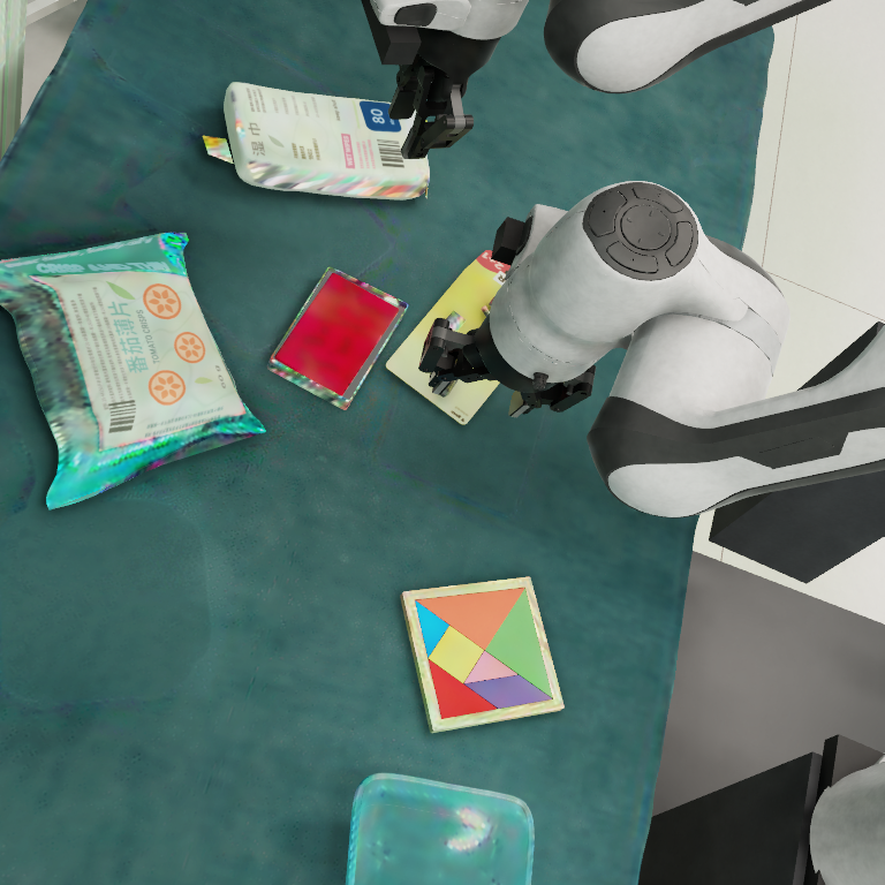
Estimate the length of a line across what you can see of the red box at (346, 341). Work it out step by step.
Physical size ≈ 8.1 cm
Edges: (298, 312), (376, 359)
Apparent size = √((376 - 298)² + (359 - 312)²) = 91 px
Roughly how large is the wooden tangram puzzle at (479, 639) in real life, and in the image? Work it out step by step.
Physical size ≈ 11.8 cm
Edges: (467, 584), (497, 721)
Apparent size = √((497 - 467)² + (721 - 584)²) = 140 px
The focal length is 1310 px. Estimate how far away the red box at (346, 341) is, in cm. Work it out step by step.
Distance from the camera = focal length × physical size / apparent size = 1310 × 8.1 / 91 = 116.6 cm
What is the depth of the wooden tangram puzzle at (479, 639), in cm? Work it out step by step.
Distance from the camera = focal length × physical size / apparent size = 1310 × 11.8 / 140 = 110.4 cm
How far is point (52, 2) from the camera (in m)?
2.10
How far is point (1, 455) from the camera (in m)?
1.04
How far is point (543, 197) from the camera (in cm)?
133.9
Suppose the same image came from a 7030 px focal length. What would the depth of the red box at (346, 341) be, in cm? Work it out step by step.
Distance from the camera = focal length × physical size / apparent size = 7030 × 8.1 / 91 = 625.7 cm
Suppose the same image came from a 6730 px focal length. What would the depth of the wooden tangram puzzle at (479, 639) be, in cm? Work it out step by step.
Distance from the camera = focal length × physical size / apparent size = 6730 × 11.8 / 140 = 567.2 cm
